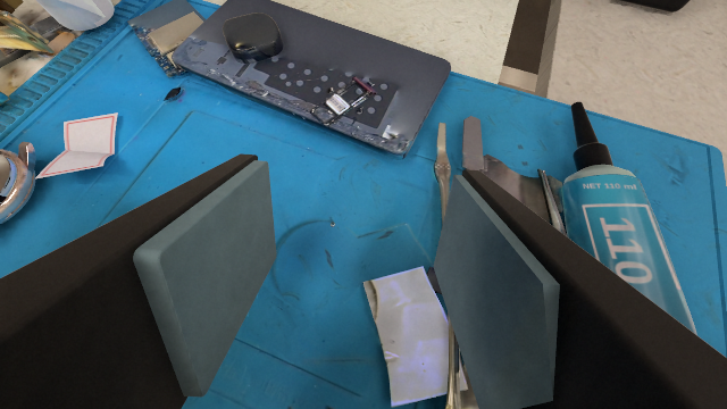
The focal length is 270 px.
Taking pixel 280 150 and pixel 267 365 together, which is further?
pixel 280 150

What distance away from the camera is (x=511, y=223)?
4.4cm

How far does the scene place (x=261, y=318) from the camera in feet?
0.39

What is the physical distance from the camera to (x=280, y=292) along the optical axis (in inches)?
4.82

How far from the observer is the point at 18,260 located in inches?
4.97

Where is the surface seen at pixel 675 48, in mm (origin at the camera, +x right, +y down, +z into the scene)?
(219, -110, 191)

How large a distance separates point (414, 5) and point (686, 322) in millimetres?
236

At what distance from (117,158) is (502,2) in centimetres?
27.9

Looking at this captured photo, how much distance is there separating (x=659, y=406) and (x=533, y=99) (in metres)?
0.19

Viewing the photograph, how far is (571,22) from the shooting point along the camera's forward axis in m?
0.20

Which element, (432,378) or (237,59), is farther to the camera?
(237,59)

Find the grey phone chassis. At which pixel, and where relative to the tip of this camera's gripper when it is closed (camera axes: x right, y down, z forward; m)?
(399, 96), offset (0.023, -0.067, 0.086)

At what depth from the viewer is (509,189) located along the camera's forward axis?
0.461 feet

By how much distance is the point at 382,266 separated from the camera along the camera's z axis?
12.7cm

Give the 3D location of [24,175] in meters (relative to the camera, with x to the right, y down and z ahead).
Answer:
(-0.166, -0.014, 0.134)

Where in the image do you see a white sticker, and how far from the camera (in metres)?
(89, 143), 0.149 metres

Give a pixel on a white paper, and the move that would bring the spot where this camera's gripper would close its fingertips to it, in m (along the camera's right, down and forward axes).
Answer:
(407,345), offset (0.020, 0.054, 0.038)

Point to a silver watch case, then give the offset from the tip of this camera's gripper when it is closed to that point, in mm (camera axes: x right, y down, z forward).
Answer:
[25,175], offset (-164, -18, 62)

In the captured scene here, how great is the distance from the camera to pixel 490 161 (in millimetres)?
147

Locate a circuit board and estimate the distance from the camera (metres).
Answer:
(151, 26), 0.184 metres

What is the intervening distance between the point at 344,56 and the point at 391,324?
15.5cm

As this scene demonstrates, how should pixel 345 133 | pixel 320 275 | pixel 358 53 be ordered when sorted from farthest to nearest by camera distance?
pixel 358 53 → pixel 345 133 → pixel 320 275
